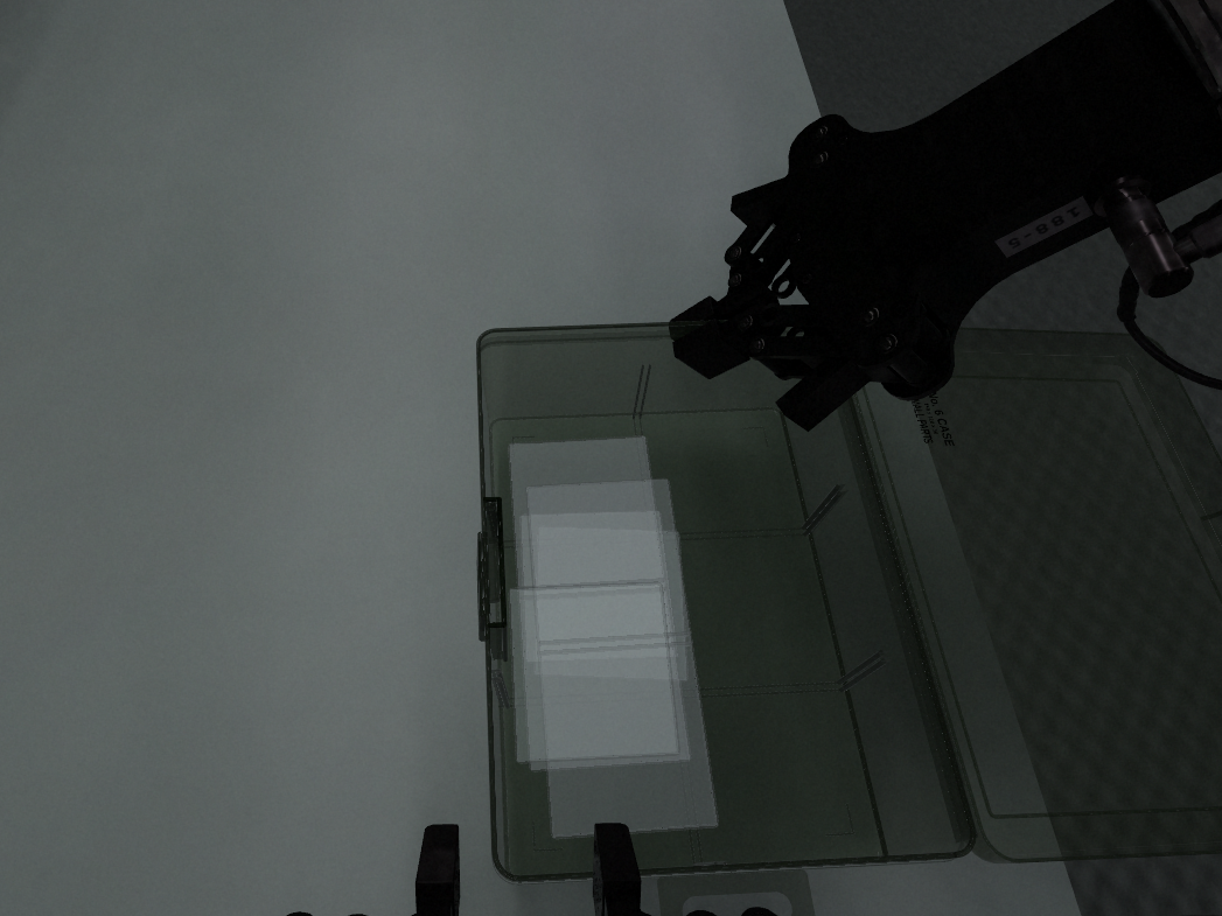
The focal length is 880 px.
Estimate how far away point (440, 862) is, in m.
0.177
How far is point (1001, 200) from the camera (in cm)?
21.6
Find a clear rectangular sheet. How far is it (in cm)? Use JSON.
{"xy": [600, 551], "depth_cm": 27.9}
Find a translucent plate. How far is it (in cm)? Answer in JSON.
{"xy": [625, 707], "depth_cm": 25.8}
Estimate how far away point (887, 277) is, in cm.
23.2
